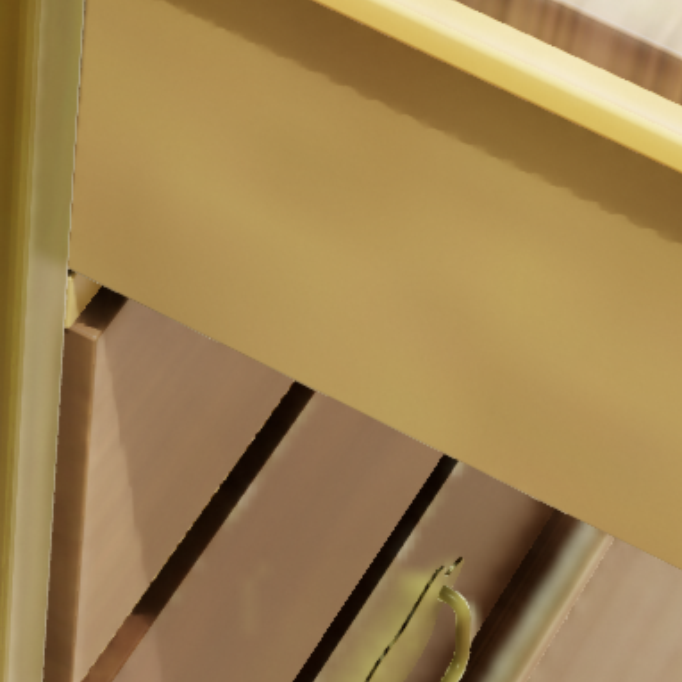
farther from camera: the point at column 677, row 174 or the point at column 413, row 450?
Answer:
The point at column 413, row 450.
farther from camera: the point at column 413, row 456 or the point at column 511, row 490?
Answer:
The point at column 511, row 490.
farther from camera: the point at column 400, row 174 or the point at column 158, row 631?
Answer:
The point at column 158, row 631.
